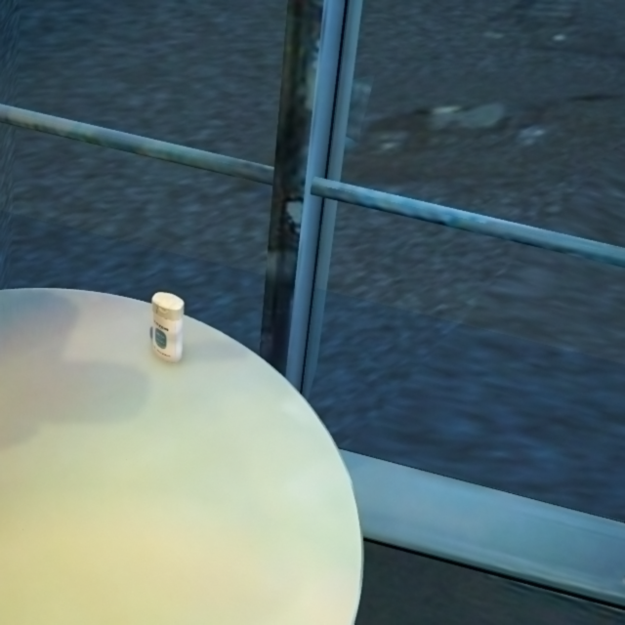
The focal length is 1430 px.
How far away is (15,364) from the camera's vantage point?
6.923 ft

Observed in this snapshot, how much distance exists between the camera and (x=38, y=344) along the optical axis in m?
2.142

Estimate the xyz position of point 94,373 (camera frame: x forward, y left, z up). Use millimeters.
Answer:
(2112, 322, -90)

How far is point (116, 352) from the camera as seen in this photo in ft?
7.037

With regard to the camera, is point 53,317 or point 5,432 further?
point 53,317

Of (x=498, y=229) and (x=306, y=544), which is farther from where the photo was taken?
(x=498, y=229)

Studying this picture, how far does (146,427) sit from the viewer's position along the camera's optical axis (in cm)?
205.1

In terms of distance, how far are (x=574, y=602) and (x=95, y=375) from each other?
147.5cm

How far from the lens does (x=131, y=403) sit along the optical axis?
207.9cm

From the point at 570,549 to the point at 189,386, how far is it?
141.9 centimetres

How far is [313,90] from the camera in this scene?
2407mm

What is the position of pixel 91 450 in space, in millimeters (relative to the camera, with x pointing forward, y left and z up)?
(2014, 311, -194)

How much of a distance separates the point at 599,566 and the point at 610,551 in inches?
2.14

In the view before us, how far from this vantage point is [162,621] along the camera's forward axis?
1.835 m

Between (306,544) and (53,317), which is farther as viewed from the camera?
(53,317)

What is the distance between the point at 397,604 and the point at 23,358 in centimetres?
129.2

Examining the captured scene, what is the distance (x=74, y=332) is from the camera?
216.4 cm

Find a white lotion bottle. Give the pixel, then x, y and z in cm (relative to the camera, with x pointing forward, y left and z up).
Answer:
(167, 334), at (209.3, 21.2, -3.2)
